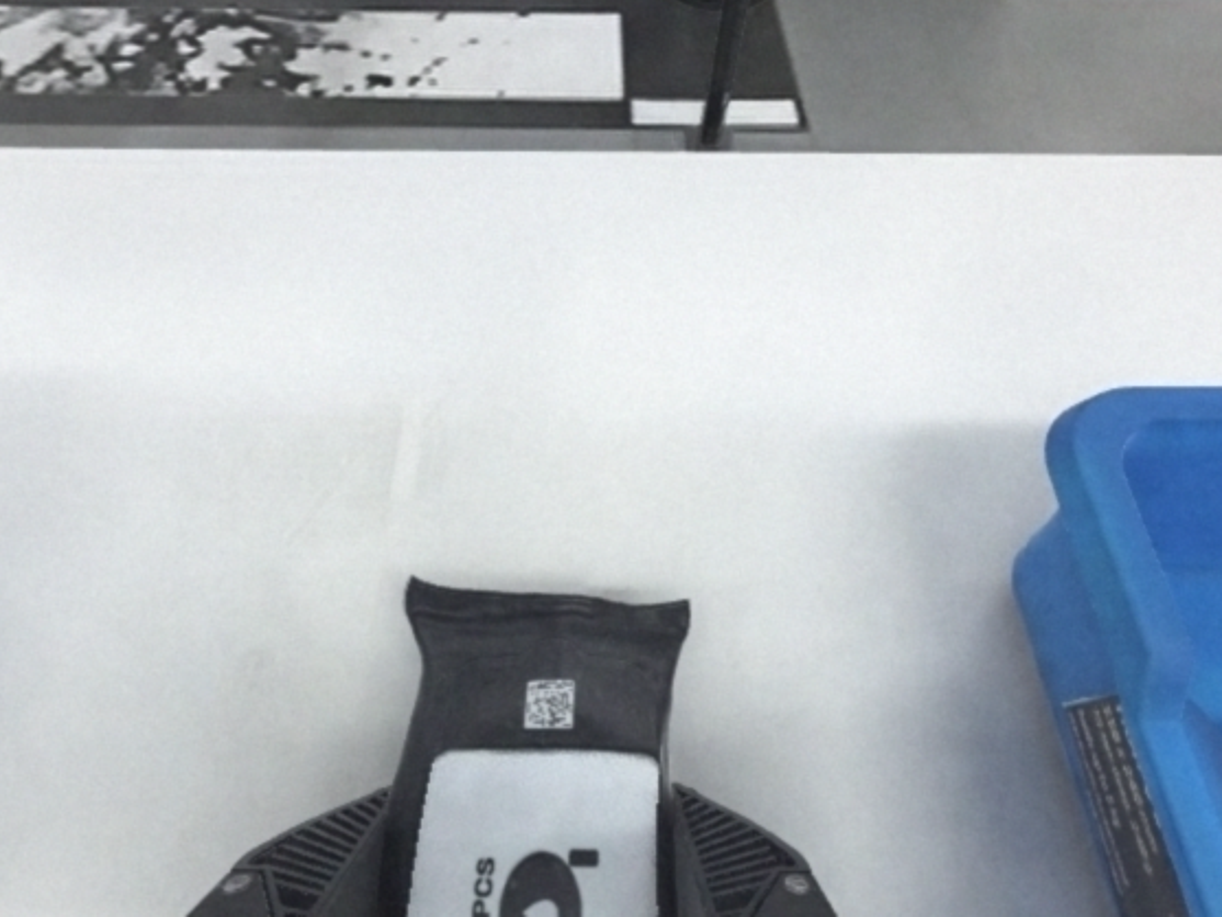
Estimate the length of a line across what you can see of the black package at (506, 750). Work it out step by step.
Real size ≈ 6.8 cm
Edges: (401, 746), (670, 758)
Size in the image = √((670 − 401)² + (758 − 746)²) = 269 px
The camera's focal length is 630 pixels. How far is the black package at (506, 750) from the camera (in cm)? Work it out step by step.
Distance = focal length × real size ÷ size in the image = 630 × 6.8 ÷ 269 = 15.9 cm
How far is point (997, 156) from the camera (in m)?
0.34
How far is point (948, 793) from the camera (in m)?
0.20
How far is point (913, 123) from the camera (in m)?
1.58
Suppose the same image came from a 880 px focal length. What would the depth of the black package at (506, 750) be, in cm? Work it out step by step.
Distance = focal length × real size ÷ size in the image = 880 × 6.8 ÷ 269 = 22.2 cm
